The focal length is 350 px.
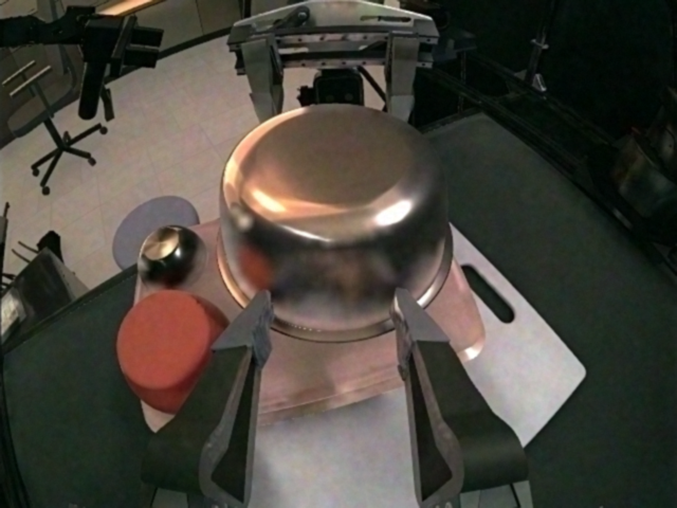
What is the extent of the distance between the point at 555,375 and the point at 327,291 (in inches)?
11.01

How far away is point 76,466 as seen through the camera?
0.227 m

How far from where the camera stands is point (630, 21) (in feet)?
1.110

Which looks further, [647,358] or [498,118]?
[498,118]

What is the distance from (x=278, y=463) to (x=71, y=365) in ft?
0.836

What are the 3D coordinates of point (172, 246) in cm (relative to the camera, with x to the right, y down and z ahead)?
(-10.2, -0.5, 19.6)

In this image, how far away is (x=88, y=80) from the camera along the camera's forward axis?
296mm

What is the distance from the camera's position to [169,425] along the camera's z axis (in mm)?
76

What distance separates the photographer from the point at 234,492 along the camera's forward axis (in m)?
0.095

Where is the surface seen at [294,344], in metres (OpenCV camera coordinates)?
(-0.024, 0.049, 0.184)

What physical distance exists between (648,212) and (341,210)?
1.591 ft

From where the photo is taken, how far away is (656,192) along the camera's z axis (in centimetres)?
31.7

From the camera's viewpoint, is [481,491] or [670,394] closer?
[481,491]

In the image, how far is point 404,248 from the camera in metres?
0.119

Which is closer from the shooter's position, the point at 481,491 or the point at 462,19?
the point at 481,491

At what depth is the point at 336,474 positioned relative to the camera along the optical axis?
236 millimetres

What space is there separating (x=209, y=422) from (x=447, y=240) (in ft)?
0.446
